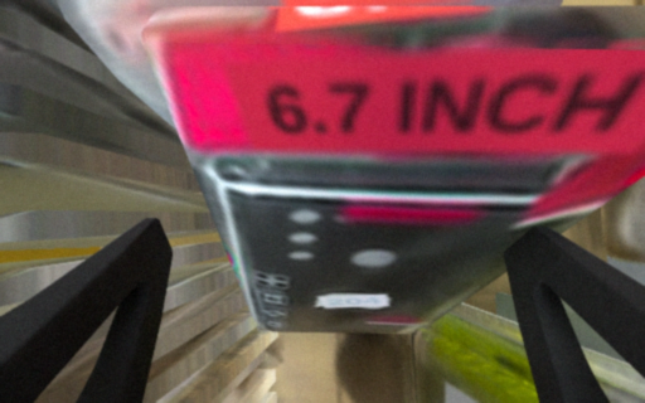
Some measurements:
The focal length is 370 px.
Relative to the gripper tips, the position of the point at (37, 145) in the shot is higher.
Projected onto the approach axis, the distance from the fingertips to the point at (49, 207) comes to 40 millimeters.
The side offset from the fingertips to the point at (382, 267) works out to 15 millimeters to the right.
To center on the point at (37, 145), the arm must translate left.
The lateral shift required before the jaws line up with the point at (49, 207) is 110 millimeters to the left.
